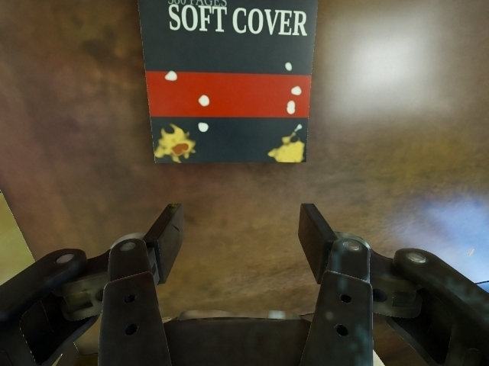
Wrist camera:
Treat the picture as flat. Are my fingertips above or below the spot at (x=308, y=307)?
Above.

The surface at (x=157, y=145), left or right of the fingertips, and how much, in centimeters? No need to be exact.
left 6

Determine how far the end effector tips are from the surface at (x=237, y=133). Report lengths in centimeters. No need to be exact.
6

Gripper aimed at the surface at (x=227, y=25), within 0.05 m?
No.

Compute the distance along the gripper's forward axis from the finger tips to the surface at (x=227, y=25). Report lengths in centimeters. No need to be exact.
4

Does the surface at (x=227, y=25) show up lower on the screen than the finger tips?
No.

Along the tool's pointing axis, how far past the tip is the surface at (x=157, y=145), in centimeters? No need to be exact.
4

